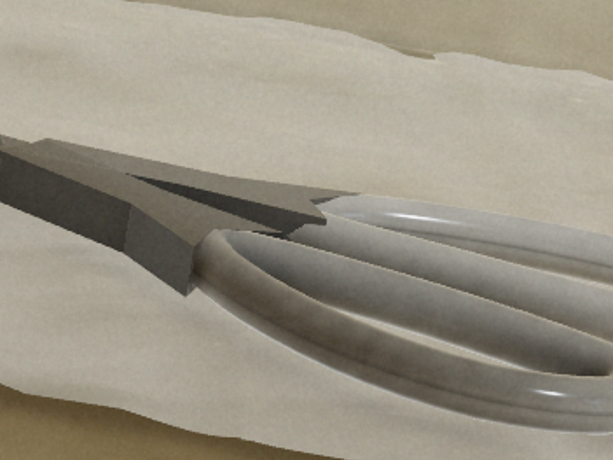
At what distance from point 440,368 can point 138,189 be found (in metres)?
0.073

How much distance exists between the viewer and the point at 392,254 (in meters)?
0.605

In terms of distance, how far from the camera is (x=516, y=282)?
59.9cm

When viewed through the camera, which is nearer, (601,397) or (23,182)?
(601,397)

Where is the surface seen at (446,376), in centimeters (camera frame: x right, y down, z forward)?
(1.7, 1.8, 55.0)

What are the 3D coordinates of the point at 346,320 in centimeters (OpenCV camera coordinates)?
(0.5, 1.1, 56.0)

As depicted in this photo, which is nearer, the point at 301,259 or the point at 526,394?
the point at 526,394

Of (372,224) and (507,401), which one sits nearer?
(507,401)

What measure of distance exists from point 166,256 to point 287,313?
0.099ft

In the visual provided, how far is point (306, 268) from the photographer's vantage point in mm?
589

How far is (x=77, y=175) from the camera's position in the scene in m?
0.609

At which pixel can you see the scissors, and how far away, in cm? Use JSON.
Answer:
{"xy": [268, 235], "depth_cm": 59.7}

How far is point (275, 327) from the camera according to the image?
1.859 ft

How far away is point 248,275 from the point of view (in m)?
0.575

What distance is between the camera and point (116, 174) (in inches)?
24.17

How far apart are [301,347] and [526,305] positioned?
4.7cm

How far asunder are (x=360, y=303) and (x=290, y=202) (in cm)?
3.3

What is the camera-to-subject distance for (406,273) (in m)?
0.604
